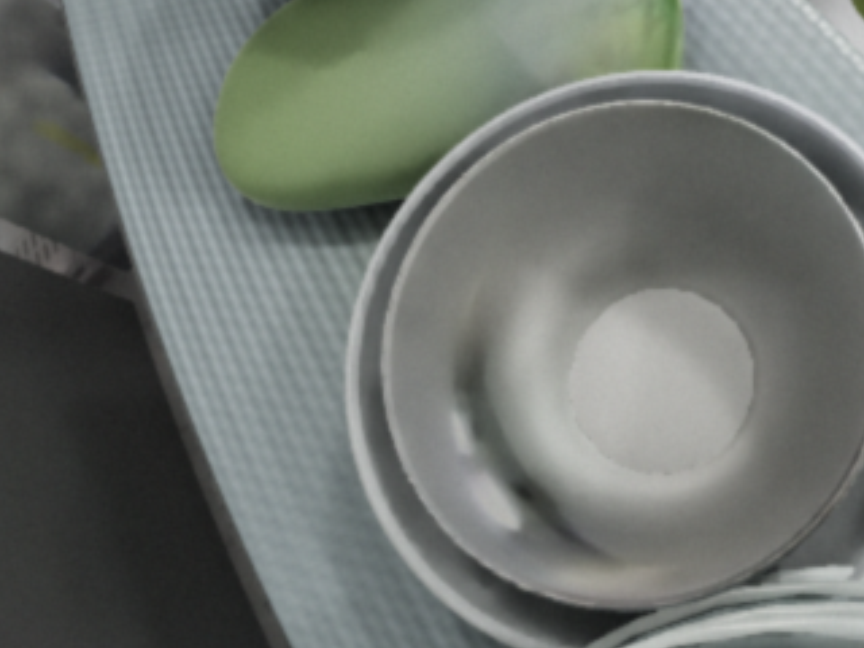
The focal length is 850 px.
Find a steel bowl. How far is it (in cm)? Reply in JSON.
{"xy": [616, 314], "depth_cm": 26.5}
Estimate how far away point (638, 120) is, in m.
0.221
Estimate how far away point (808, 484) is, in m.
0.212
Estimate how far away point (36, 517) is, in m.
1.277
